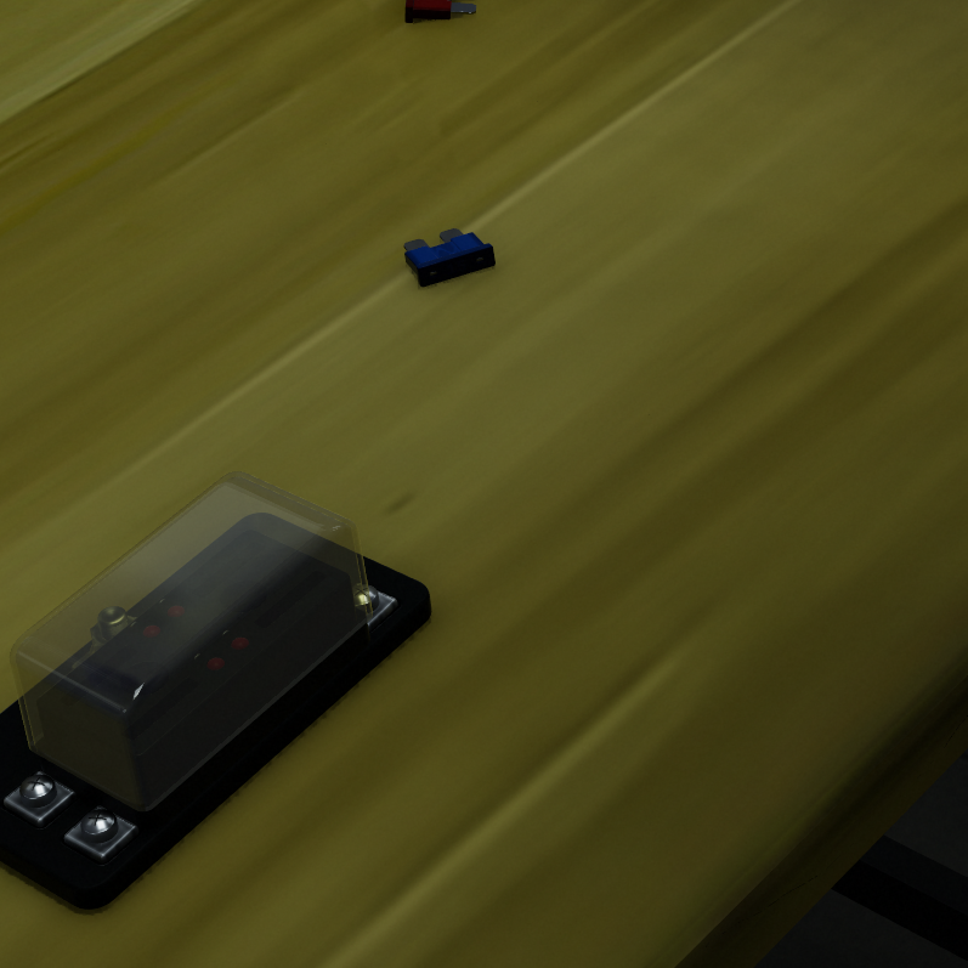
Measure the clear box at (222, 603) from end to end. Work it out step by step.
True span ≈ 7.2 cm
Edge pixels: (45, 758), (330, 510)
Apparent span = √((330 - 45)² + (758 - 510)²) = 378 px
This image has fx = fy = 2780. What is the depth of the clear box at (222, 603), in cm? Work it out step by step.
Depth = focal length × true span / apparent span = 2780 × 7.2 / 378 = 53.0 cm
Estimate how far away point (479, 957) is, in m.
0.489
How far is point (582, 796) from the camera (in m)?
0.518
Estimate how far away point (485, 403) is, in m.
0.621
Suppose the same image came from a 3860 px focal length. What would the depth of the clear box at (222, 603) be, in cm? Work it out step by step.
Depth = focal length × true span / apparent span = 3860 × 7.2 / 378 = 73.5 cm
